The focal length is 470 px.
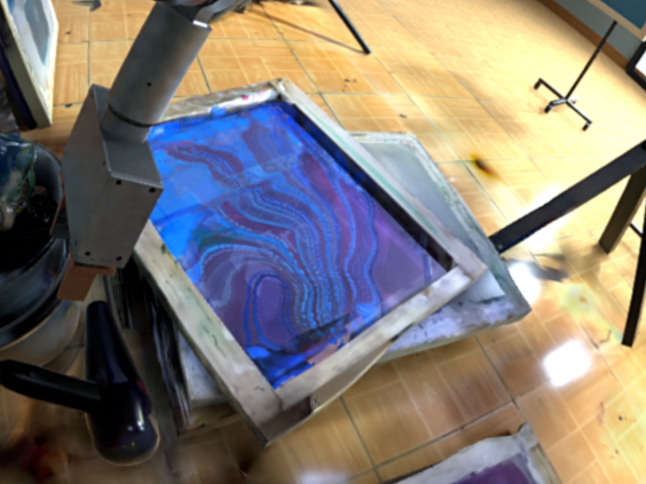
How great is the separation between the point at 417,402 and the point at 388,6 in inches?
70.69

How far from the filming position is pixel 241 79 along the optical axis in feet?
3.942

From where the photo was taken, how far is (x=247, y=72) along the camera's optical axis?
123.3cm

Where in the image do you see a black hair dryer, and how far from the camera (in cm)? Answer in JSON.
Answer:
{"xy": [127, 404], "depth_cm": 52.1}

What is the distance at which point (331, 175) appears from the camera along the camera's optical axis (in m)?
0.879

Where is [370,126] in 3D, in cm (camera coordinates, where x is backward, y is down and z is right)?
(-121.8, -30.7, 12.5)

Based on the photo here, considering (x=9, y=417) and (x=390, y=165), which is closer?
(x=9, y=417)

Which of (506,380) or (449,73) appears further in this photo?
(449,73)

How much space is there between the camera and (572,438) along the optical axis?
753mm

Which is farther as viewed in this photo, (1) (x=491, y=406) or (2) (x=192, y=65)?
(2) (x=192, y=65)

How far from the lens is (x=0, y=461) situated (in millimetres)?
489

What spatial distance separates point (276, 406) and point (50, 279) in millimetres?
311

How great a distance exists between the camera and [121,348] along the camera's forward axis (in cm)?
59.6

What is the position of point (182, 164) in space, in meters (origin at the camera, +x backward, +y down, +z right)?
(-0.791, -0.135, -0.246)

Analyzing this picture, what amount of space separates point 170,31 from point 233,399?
0.414 meters

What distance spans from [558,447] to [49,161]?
93.6 centimetres

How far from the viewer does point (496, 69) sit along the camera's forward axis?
1808 mm

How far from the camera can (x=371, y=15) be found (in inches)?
70.12
